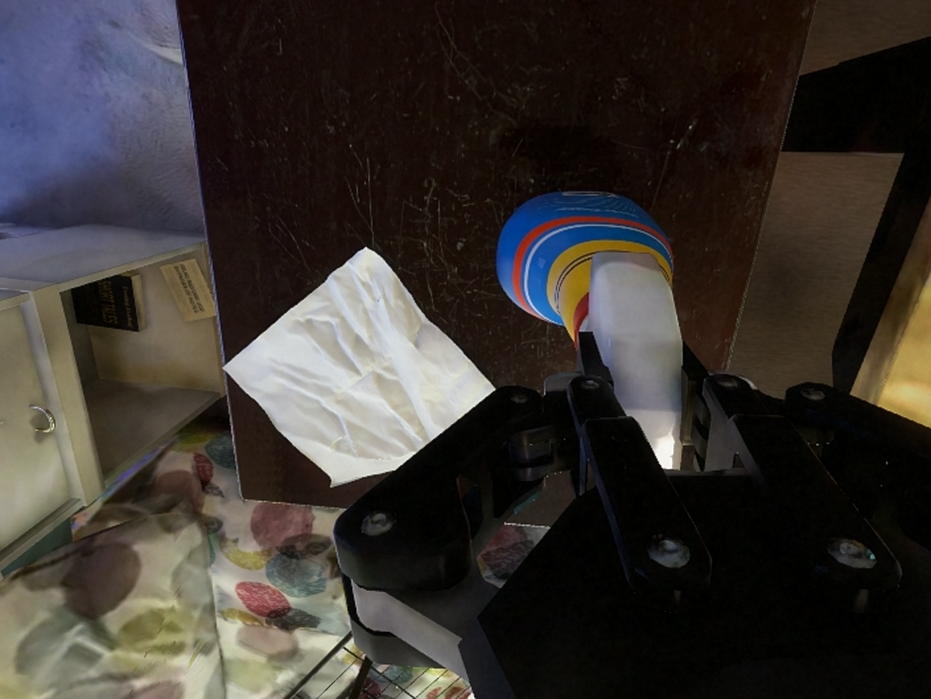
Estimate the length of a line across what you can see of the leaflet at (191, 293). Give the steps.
Physical size ~ 14.7 cm
Endpoints: (178, 263), (202, 318)
Size in pixels = sqrt((202 - 178)**2 + (318 - 263)**2) = 60 px
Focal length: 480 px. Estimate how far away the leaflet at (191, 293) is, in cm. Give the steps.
Depth = focal length * physical size / size in pixels = 480 * 14.7 / 60 = 117.6 cm
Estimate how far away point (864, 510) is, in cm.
11.0
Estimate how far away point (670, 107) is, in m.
0.378
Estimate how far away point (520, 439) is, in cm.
11.7
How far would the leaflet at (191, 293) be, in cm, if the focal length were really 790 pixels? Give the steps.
Depth = focal length * physical size / size in pixels = 790 * 14.7 / 60 = 193.6 cm
